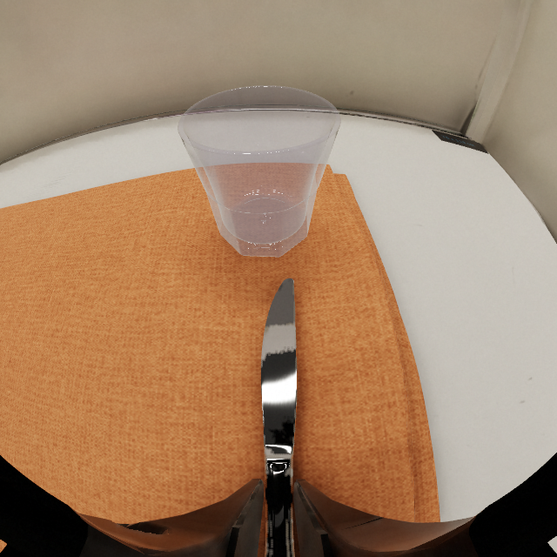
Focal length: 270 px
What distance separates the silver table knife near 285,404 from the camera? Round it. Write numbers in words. Eleven centimetres
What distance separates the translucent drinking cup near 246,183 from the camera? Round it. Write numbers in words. Twelve centimetres
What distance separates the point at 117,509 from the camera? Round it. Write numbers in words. Nine centimetres
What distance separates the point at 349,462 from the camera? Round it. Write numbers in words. Ten centimetres
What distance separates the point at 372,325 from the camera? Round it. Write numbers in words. Fifteen centimetres
